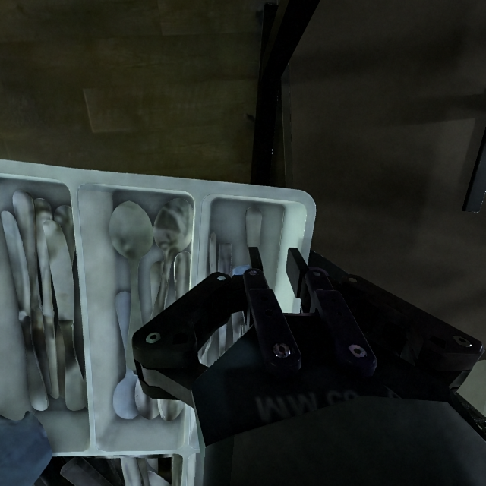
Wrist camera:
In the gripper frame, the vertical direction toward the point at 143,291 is down.
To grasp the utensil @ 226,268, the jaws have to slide left.
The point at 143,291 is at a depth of 9.1 inches.
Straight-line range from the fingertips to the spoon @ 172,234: 4.1 inches.
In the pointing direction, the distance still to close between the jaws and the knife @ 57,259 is 1.3 inches.
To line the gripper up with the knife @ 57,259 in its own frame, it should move 7.8 inches to the left and 0.6 inches down.
